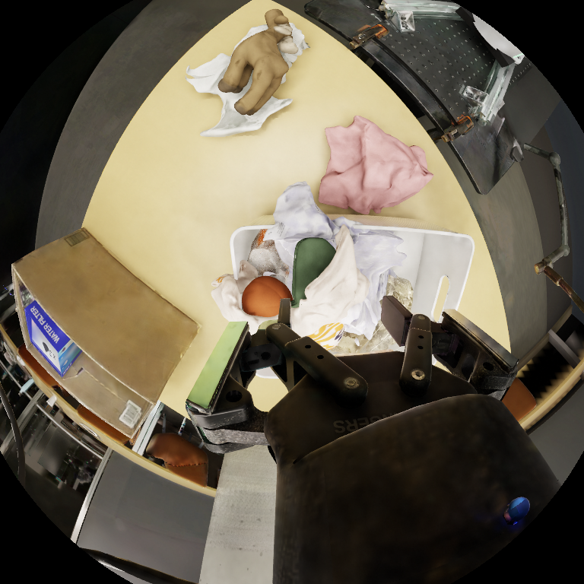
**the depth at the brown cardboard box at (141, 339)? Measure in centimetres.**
41.3 centimetres

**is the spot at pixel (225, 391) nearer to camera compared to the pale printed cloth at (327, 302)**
yes

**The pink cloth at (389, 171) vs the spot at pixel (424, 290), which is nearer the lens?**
the pink cloth at (389, 171)

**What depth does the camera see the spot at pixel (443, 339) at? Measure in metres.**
0.110 metres

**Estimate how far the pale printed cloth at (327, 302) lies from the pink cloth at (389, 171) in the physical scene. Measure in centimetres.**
23.9 centimetres

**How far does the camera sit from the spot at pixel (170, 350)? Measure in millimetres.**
453 millimetres

